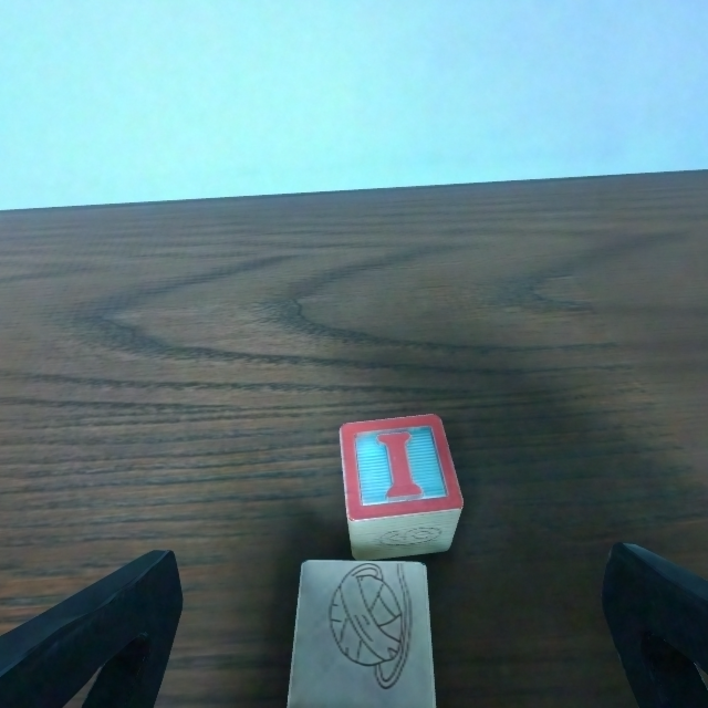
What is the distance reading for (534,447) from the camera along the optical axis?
16.1 cm

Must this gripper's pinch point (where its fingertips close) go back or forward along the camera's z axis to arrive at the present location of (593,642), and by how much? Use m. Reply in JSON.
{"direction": "forward", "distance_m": 0.031}

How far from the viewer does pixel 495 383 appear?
0.592ft

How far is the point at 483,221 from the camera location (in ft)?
0.841

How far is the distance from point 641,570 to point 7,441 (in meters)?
0.201

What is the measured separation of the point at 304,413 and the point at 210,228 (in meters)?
0.144

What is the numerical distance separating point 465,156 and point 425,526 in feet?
0.976

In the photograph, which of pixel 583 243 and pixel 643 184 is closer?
pixel 583 243

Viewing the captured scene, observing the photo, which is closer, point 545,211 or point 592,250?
point 592,250

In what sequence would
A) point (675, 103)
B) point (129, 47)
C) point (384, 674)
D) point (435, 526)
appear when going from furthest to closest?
point (675, 103) > point (129, 47) > point (435, 526) > point (384, 674)

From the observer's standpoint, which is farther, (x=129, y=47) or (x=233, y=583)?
(x=129, y=47)

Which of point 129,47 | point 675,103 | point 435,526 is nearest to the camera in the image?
point 435,526

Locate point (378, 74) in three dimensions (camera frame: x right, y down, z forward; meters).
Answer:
(0.016, -0.181, 0.299)

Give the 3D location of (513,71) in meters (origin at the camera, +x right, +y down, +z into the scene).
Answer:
(0.104, -0.184, 0.300)

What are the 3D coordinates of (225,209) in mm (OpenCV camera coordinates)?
(-77, -87, 277)

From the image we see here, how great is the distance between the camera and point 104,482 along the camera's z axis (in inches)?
6.25

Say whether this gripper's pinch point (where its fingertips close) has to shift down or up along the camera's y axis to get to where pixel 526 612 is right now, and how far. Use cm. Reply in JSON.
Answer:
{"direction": "down", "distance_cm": 2.7}

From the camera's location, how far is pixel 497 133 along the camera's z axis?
32.9 centimetres

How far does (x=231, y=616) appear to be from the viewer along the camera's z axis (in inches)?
5.09

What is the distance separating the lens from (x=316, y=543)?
0.466 feet

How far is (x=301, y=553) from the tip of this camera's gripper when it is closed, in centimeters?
5.7

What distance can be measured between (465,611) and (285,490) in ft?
0.213

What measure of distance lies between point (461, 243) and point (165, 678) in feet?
0.709

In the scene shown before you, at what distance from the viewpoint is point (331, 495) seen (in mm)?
152

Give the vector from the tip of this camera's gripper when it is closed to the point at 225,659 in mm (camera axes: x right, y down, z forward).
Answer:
(-40, 38, 32)

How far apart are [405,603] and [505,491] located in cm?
6.2

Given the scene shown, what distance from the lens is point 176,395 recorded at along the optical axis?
0.601 feet
